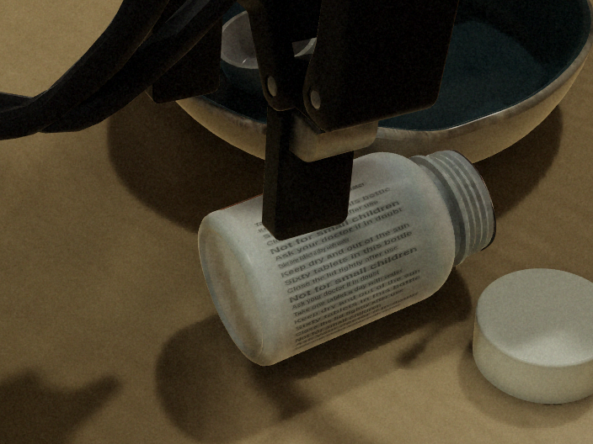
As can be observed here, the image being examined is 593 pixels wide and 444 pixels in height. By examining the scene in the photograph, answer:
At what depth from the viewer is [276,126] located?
0.278 metres

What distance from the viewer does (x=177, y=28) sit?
0.159 m

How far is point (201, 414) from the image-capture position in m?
0.362

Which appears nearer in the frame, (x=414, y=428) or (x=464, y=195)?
(x=414, y=428)

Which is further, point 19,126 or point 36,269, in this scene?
point 36,269

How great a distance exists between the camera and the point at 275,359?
358 mm

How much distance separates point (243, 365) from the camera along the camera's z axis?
1.238ft

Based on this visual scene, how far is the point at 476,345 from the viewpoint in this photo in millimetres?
368

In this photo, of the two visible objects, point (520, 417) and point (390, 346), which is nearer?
point (520, 417)

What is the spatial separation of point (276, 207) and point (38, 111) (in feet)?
0.399

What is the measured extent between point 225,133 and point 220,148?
0.119 ft

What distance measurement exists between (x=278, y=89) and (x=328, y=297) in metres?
0.102

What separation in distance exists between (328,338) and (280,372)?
2.1 cm

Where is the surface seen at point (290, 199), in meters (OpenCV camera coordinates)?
(-0.002, -0.005, 0.289)

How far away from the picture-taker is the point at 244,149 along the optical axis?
1.454ft

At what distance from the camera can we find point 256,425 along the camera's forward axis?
358mm

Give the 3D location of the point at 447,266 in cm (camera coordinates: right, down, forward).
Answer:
(4.7, 1.4, 37.2)

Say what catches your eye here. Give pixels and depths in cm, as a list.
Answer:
- white bottle cap (567,327): 36.0 cm
- white pill bottle (307,298): 34.9 cm
